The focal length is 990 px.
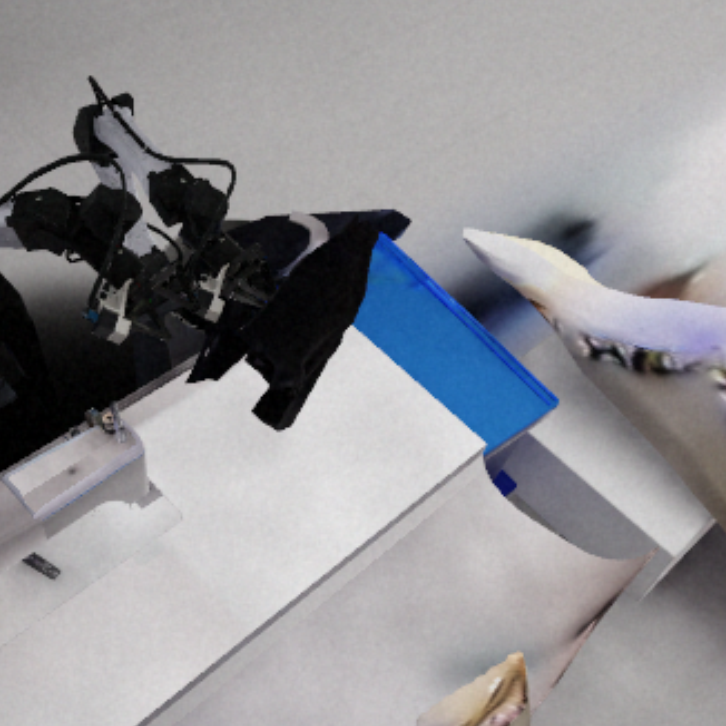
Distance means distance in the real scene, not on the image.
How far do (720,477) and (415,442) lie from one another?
906 millimetres

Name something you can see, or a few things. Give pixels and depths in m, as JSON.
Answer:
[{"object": "sewing machine", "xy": [76, 502], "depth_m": 1.514}]

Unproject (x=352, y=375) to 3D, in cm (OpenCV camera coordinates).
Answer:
(-2.0, 2.5, 198.3)

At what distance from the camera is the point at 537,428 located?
256.1cm

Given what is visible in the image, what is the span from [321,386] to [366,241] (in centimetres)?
40.8

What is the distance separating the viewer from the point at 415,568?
6.130 ft

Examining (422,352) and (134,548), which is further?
(422,352)

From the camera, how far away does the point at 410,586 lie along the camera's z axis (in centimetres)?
185.3

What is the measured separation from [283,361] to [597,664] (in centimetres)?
138.1

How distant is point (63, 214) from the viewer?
1.44 metres

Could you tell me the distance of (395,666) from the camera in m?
1.77

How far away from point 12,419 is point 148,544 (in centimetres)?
115.9

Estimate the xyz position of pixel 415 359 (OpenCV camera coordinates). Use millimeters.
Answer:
(111, -7, 2097)

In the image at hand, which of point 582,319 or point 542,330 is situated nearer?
point 582,319

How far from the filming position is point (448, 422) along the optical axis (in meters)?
1.94

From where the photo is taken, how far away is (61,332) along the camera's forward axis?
9.484ft

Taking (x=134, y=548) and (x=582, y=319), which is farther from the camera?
(x=582, y=319)

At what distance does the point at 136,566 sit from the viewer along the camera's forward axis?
1669 millimetres
